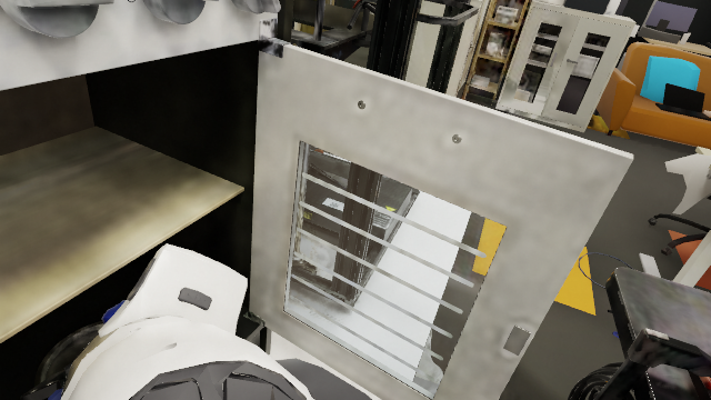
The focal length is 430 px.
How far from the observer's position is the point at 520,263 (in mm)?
319

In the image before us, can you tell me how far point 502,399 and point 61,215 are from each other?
1.637 m

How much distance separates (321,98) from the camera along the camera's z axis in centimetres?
35.0

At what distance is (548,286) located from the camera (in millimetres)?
314

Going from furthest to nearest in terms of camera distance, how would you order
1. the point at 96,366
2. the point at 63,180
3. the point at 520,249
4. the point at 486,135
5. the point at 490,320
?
the point at 63,180 → the point at 490,320 → the point at 520,249 → the point at 486,135 → the point at 96,366

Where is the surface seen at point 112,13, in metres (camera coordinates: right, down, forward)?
(-0.130, -0.100, 0.229)

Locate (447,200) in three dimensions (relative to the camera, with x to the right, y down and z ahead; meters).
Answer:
(0.070, 0.000, 0.329)

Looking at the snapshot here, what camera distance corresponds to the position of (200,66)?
1.360 ft

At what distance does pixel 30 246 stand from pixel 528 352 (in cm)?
187.0

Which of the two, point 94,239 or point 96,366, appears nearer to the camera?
point 96,366

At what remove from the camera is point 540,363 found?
1767 mm

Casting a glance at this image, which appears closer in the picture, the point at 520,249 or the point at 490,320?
the point at 520,249

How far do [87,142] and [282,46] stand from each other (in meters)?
0.296

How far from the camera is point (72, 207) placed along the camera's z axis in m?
0.391

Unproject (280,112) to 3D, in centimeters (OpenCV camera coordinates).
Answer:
(-6.6, -7.7, 37.8)

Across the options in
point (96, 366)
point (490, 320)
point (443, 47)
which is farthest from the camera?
point (443, 47)

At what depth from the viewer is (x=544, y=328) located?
194.3 centimetres

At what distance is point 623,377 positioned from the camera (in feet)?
1.335

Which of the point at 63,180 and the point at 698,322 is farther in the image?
the point at 698,322

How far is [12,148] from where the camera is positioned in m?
0.457

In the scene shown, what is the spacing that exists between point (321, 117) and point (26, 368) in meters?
0.402

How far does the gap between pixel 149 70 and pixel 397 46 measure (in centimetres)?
26.4

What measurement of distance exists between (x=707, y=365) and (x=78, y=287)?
520 mm
